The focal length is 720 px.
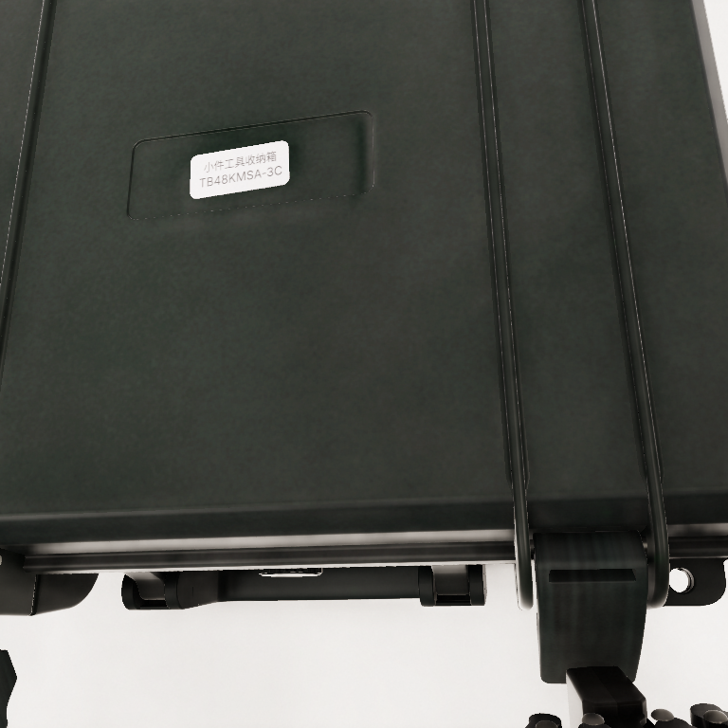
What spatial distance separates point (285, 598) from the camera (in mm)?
269

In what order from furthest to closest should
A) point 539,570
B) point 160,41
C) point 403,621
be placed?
1. point 403,621
2. point 160,41
3. point 539,570

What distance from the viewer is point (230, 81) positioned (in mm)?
218

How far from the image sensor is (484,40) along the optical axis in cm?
20.3

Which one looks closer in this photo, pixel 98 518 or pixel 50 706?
pixel 98 518

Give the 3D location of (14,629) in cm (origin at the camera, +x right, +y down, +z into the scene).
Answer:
(-15.2, 11.6, 31.3)

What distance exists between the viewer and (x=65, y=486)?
188 millimetres

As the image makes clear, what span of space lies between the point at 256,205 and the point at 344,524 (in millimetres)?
93

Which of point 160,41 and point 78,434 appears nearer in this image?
point 78,434

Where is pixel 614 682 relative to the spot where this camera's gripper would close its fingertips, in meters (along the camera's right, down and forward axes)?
(0.002, -0.010, -0.013)

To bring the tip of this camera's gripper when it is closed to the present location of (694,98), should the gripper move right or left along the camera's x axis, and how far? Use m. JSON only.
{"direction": "right", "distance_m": 0.030}

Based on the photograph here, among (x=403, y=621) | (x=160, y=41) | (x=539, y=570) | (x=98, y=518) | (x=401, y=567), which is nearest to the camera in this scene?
(x=539, y=570)

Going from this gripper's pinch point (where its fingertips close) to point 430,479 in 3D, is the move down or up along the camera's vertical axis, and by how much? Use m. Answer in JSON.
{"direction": "up", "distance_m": 0.055}

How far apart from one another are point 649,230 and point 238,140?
0.117 m

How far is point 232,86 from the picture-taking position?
21.7 centimetres

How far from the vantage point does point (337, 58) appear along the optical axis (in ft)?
0.699

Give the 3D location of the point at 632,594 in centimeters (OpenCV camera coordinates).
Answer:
(6.1, 5.2, 16.3)

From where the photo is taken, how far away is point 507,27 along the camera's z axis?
20.5 centimetres

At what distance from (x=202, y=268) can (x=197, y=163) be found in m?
0.035

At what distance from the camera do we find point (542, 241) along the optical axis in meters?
0.184

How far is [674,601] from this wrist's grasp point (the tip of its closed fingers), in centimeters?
3.2

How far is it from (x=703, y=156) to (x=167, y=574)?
7.96 inches

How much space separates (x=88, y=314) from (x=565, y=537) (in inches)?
5.52

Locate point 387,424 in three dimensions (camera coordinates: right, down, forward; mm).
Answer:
(6, 15, 177)

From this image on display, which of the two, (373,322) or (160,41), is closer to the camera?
(373,322)

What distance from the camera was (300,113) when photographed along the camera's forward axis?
0.688 feet

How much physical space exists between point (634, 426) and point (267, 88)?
141mm
